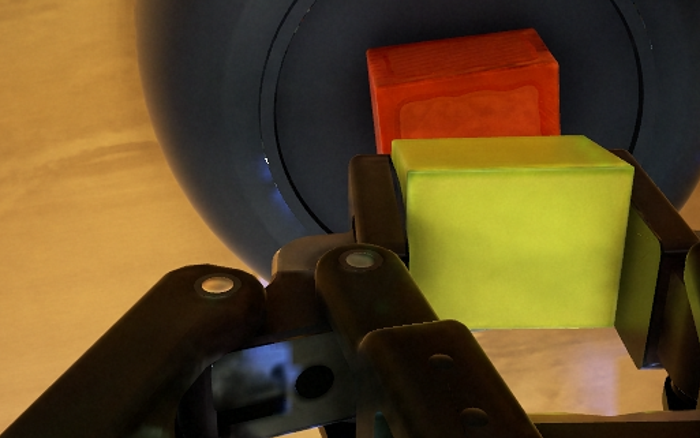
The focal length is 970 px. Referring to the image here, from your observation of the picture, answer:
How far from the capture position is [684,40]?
21.8 centimetres

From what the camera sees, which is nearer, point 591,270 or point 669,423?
point 669,423

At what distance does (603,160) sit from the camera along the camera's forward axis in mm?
148

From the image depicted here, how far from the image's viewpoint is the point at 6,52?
280mm

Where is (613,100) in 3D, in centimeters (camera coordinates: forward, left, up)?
(22.4, -6.1, 2.7)

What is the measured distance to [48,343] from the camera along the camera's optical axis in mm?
324

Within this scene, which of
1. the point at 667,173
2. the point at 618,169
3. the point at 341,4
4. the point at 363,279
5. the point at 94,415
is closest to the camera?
the point at 94,415

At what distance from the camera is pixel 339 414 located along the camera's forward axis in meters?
0.13

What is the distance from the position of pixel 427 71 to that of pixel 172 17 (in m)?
0.07

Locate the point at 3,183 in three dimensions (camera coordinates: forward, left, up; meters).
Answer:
(0.298, 0.108, 0.011)

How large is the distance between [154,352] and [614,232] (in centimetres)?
7.6

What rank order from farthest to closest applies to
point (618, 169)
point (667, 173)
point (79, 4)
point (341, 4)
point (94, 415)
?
point (79, 4) → point (667, 173) → point (341, 4) → point (618, 169) → point (94, 415)

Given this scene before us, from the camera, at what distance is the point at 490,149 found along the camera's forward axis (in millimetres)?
158

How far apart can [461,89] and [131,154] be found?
138 mm

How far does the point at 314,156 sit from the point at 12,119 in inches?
4.45

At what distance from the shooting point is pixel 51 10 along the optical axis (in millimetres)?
275

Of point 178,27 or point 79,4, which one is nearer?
point 178,27

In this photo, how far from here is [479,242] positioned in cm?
14.8

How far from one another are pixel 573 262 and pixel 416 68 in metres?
0.06

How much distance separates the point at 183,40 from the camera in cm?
22.3

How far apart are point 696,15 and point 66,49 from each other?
173 mm

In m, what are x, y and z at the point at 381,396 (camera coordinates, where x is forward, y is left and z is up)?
(0.099, -0.003, -0.018)

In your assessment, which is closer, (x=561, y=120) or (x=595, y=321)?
(x=595, y=321)
